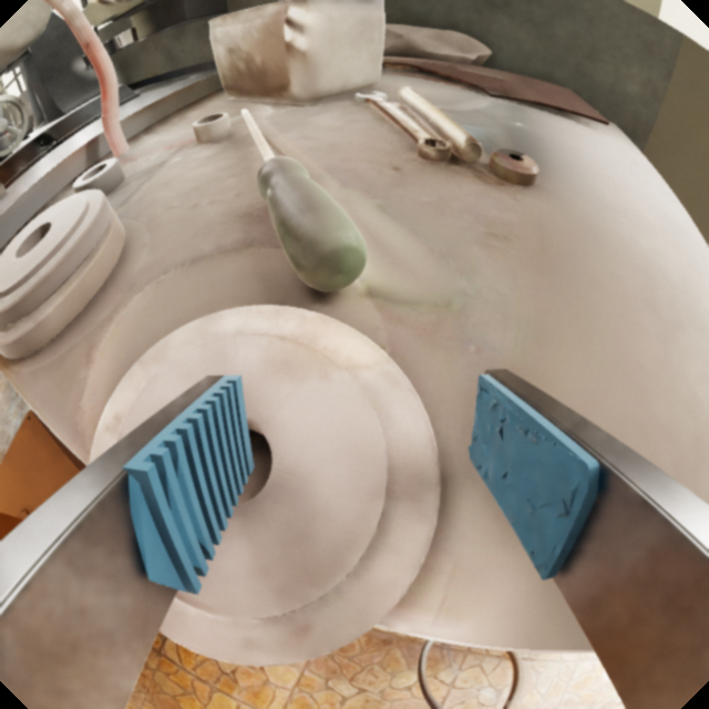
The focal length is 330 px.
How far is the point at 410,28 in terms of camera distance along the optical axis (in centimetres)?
32.6

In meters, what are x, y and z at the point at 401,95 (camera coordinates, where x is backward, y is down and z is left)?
(-0.235, -0.234, -0.043)

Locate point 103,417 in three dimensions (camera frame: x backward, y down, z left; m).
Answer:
(-0.086, 0.021, 0.082)

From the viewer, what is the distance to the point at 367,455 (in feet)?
0.259

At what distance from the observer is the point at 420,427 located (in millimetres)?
85

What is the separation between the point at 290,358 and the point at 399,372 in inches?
1.23

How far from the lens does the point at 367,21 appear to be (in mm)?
205

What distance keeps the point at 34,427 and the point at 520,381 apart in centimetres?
99.4

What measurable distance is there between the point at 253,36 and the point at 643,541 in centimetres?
39.2

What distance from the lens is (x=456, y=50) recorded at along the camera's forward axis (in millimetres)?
326

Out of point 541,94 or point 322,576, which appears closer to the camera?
point 322,576

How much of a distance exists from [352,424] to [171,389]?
2.18 inches

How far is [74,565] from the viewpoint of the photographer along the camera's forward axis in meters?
0.020

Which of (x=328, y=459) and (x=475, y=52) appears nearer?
(x=328, y=459)

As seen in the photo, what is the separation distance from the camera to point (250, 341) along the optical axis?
97 mm

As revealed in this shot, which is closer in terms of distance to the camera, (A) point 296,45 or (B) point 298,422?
(B) point 298,422

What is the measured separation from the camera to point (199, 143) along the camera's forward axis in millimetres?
212
